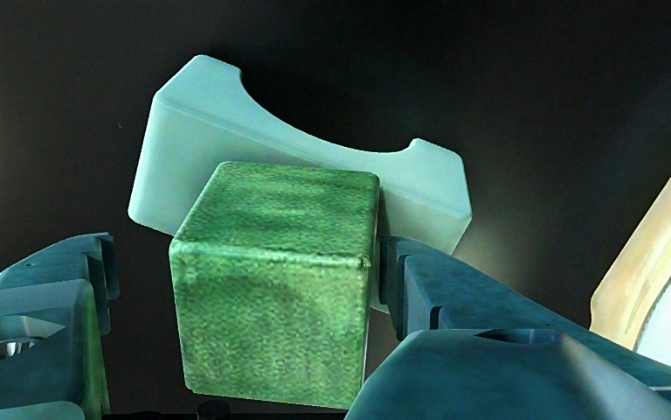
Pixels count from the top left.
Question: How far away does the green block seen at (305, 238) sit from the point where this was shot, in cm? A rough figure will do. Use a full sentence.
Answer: By my estimate, the green block seen at (305, 238) is 9 cm from the camera.

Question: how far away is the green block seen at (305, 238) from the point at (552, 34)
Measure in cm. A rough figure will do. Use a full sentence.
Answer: The 3D distance between the point at (552, 34) and the green block seen at (305, 238) comes to 7 cm.

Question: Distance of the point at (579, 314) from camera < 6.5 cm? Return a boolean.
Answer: False

